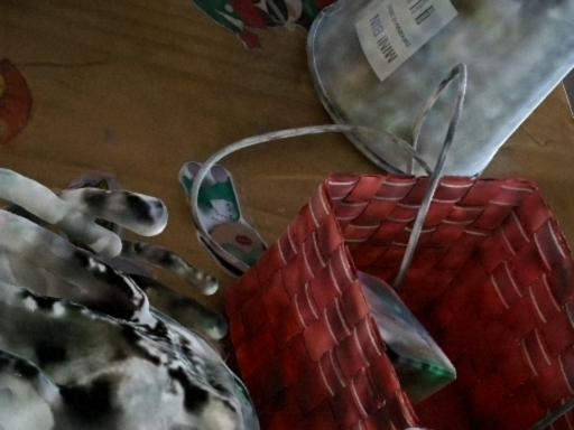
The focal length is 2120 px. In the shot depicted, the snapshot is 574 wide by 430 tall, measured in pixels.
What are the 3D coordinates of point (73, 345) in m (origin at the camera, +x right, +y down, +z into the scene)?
(-0.075, 0.046, 0.751)

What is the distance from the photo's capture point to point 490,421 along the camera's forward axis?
3.105 ft

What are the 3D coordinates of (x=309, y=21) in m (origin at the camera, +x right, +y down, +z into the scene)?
(0.011, -0.096, 1.054)

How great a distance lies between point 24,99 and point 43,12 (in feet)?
0.18

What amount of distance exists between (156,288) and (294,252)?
3.08 inches

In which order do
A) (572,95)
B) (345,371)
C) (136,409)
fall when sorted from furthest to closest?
(572,95)
(345,371)
(136,409)

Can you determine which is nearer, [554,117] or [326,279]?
[326,279]

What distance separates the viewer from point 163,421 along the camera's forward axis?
0.74 m

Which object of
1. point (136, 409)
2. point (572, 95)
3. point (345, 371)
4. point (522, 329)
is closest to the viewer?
point (136, 409)

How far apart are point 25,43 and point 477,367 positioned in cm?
24.8

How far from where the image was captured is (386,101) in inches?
39.50

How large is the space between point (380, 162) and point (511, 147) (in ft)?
0.35

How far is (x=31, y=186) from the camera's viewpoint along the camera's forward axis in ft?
2.57

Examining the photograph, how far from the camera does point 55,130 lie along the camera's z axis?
2.978 feet

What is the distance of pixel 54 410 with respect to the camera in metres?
0.73

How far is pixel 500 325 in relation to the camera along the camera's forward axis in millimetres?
944

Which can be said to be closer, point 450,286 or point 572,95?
point 450,286

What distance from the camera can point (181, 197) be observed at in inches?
36.62

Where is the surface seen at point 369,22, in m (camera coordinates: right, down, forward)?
(0.039, -0.091, 1.006)

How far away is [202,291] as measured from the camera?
2.648 feet

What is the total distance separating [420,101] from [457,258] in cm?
8.5

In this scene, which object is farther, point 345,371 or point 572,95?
point 572,95

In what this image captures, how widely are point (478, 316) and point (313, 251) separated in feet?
0.42
